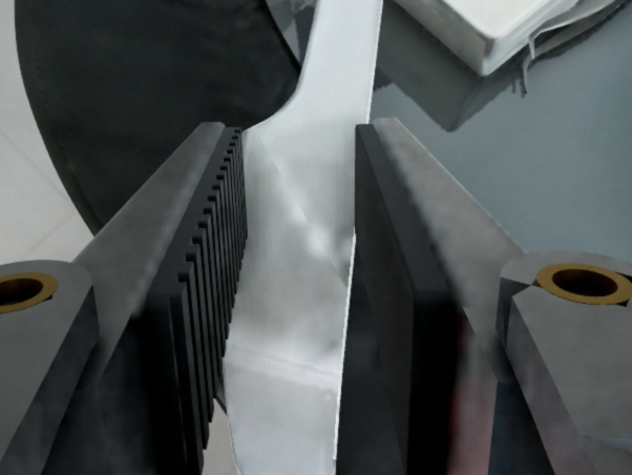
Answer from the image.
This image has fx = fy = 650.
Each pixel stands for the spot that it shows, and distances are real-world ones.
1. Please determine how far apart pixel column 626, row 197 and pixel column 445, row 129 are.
Approx. 6.1 cm
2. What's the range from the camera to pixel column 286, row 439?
Approx. 10.8 cm
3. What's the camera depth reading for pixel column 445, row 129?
Approx. 22.1 cm
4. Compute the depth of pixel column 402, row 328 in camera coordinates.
Approx. 6.1 cm
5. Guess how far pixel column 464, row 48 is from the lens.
Approx. 21.6 cm
